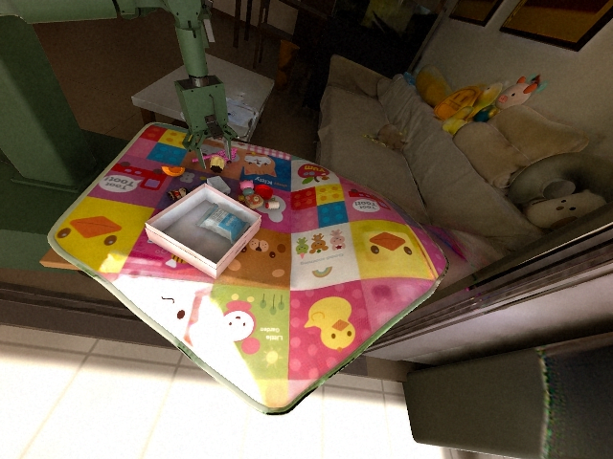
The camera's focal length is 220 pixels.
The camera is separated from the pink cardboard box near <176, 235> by 0.572 m.
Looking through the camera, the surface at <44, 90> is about 0.588 m away.
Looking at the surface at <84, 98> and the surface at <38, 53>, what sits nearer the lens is the surface at <38, 53>.
